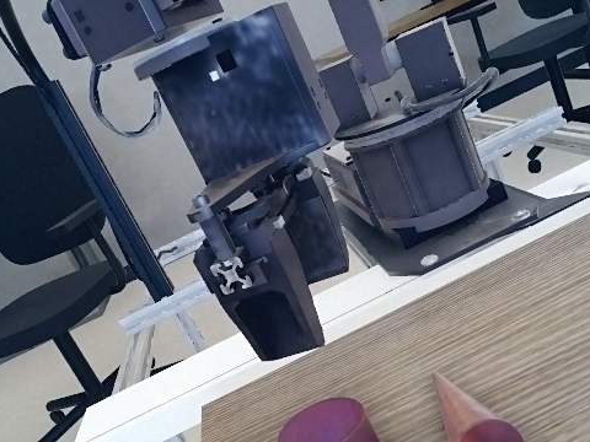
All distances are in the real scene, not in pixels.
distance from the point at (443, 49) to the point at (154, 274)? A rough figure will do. 36 centimetres
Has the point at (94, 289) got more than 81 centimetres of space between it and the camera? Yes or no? Yes
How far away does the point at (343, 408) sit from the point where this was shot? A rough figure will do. 27 centimetres
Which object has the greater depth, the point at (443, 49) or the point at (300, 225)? The point at (443, 49)
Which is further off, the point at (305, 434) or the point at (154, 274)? The point at (154, 274)
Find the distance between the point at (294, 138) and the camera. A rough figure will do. 20 centimetres
